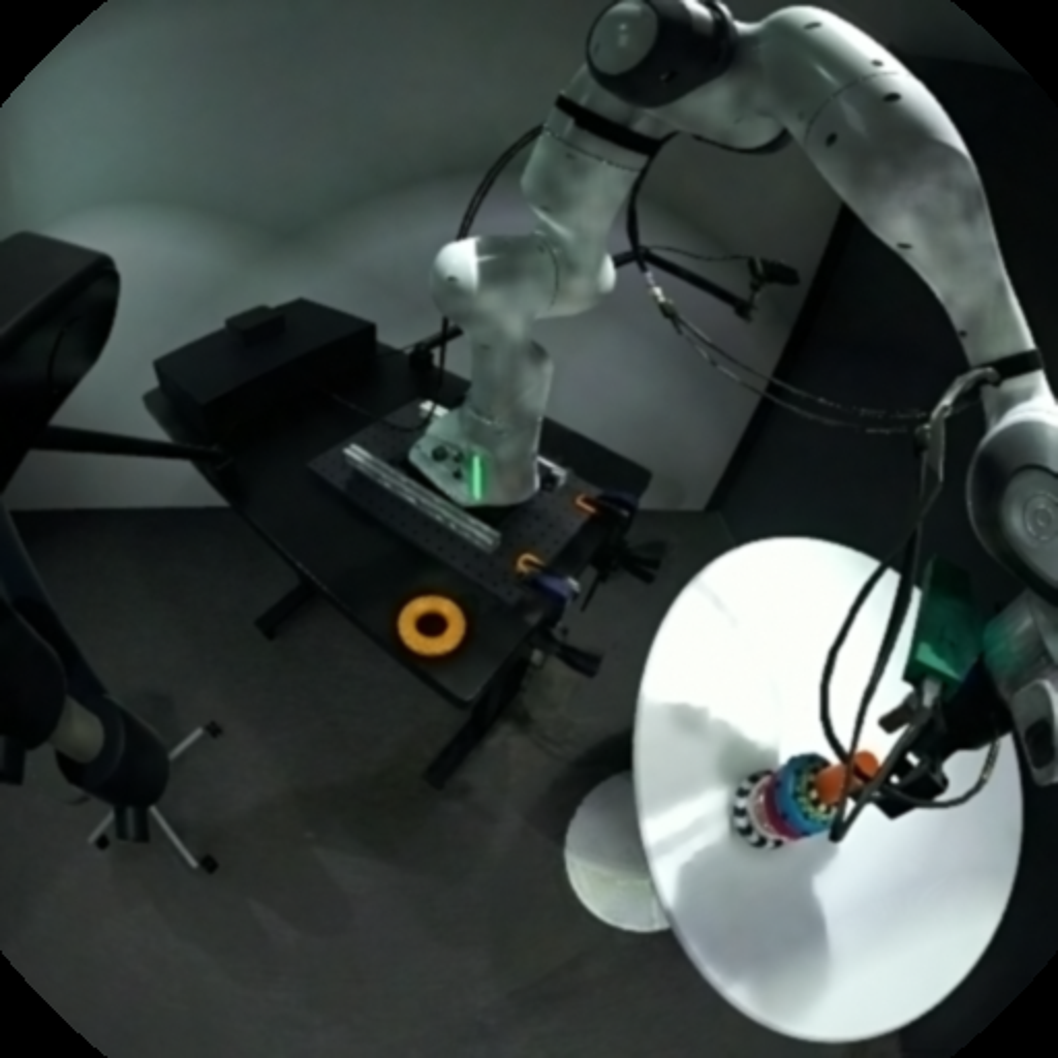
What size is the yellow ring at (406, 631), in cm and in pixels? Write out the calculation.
Physical span ~ 8.6 cm
Opposite edges: (399, 625), (464, 625)
Apparent span = 464 - 399 = 65 px
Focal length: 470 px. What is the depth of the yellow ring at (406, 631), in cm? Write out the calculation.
Depth = focal length * physical span / apparent span = 470 * 8.6 / 65 = 62.2 cm
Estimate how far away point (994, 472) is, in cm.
16.4
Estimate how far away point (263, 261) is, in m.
1.249
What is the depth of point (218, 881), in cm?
95.1
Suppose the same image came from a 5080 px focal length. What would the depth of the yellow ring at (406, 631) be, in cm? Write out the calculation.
Depth = focal length * physical span / apparent span = 5080 * 8.6 / 65 = 672.1 cm
